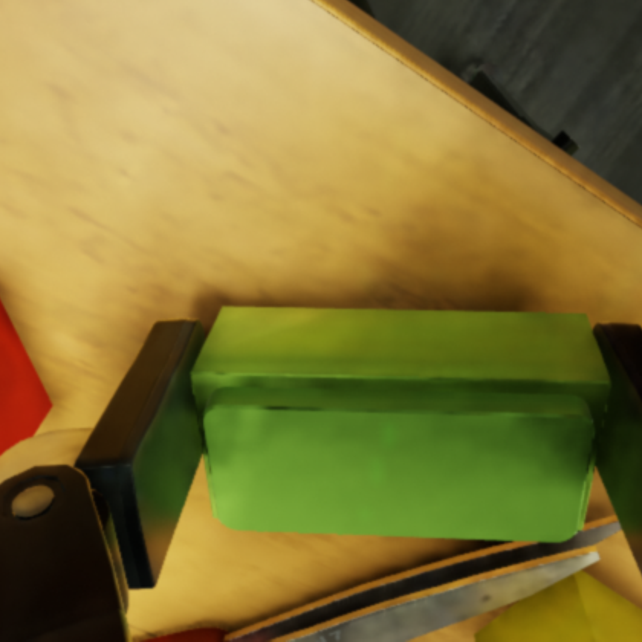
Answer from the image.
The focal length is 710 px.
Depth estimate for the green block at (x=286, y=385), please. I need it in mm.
109mm
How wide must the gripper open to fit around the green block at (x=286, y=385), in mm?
37mm
